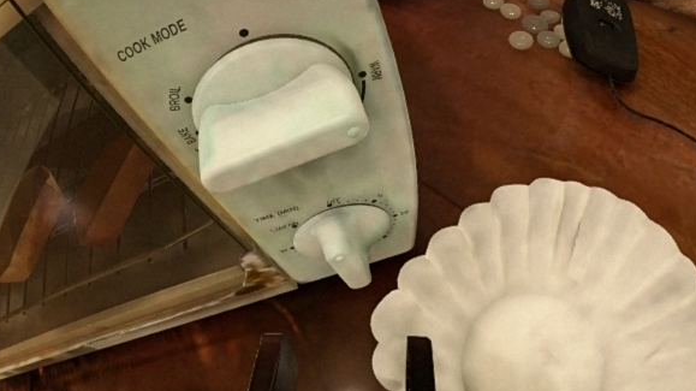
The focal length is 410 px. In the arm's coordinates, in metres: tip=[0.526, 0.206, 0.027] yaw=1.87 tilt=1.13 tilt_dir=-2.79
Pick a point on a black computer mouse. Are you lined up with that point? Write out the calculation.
Black computer mouse: pixel (589, 21)
Going straight down, the gripper lands at: (387, 375)
Error right in the picture: about 0.147 m
Error up in the picture: about 0.223 m
Picture right, in the arm's axes = (cos(yaw), sin(yaw)) = (cos(1.87), sin(1.87)) = (-0.295, 0.956)
Picture up, in the arm's axes = (-sin(yaw), cos(yaw)) = (-0.956, -0.295)
Move = error right * picture right + error up * picture up = 0.147 * (-0.295, 0.956) + 0.223 * (-0.956, -0.295) = (-0.257, 0.075) m
New position = tip + move = (0.526, 0.206) + (-0.257, 0.075) = (0.269, 0.281) m
Distance to move = sqrt((-0.257)^2 + 0.075^2) = 0.268 m
Lined up (within 0.02 m)? 0.268 >= 0.02, so no
